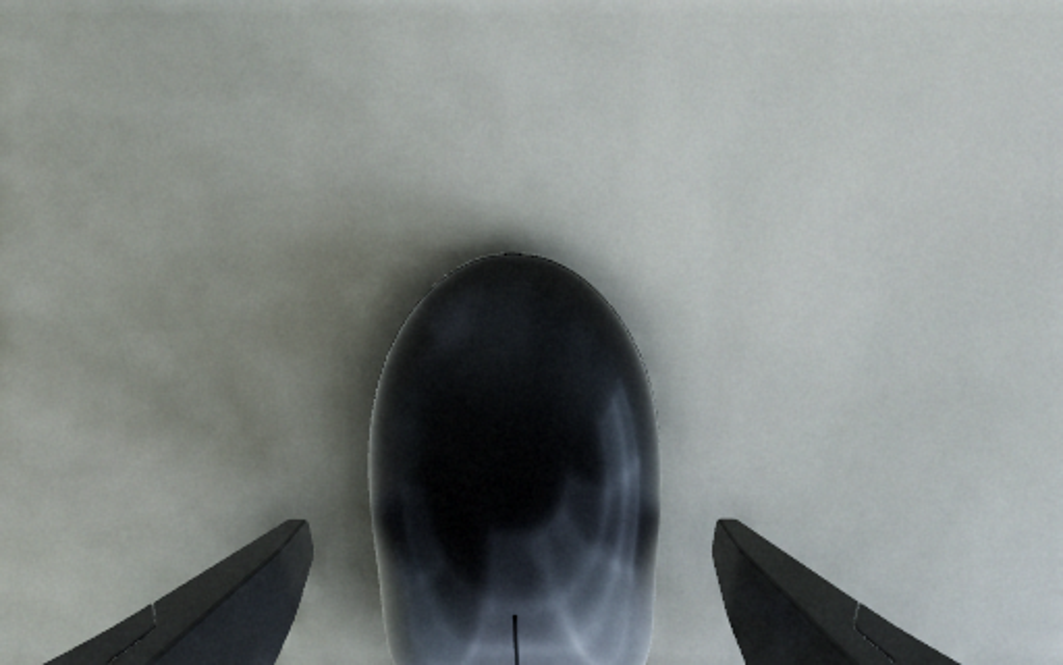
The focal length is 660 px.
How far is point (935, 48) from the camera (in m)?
0.112
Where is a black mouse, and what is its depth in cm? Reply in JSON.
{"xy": [459, 451], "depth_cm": 10.7}
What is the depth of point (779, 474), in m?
0.149
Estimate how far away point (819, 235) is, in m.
0.125
